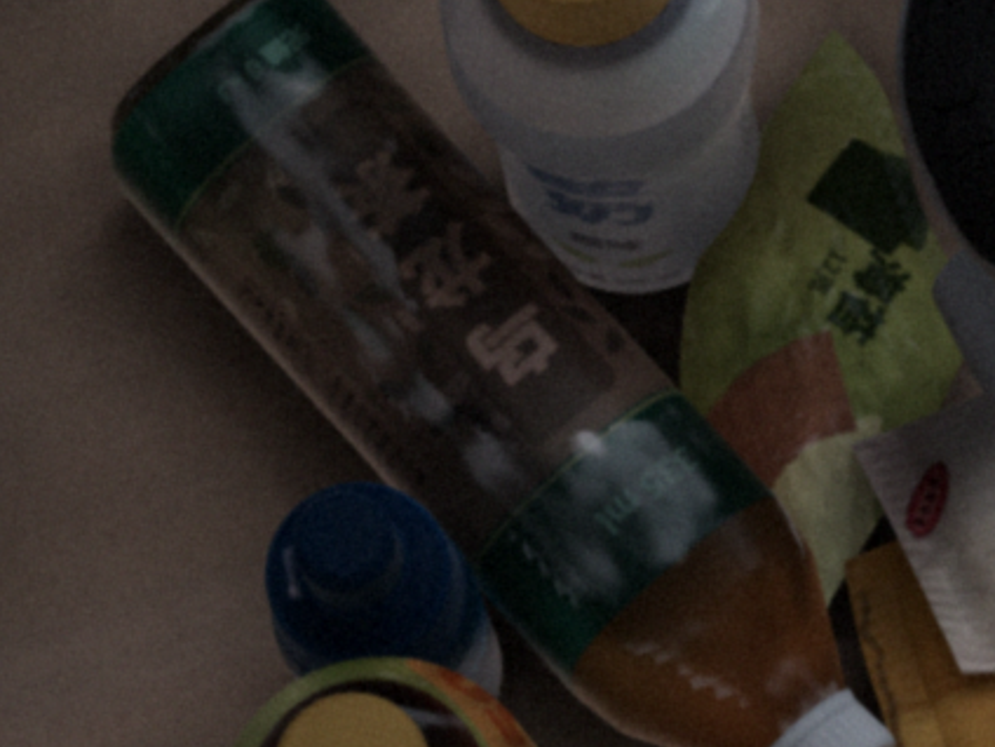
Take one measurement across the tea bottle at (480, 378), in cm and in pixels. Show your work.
Physical span ≈ 20.2 cm
Opposite edges: (178, 43), (792, 725)
Span in the image = √((792 − 178)² + (725 − 43)²) = 918 px
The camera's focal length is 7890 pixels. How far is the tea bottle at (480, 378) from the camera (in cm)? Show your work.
Distance = focal length × physical span / span in the image = 7890 × 20.2 / 918 = 173.6 cm
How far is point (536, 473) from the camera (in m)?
1.706
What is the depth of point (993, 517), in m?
1.724
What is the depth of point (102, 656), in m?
1.764
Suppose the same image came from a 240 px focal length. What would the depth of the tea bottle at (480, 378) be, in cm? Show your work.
Distance = focal length × physical span / span in the image = 240 × 20.2 / 918 = 5.3 cm
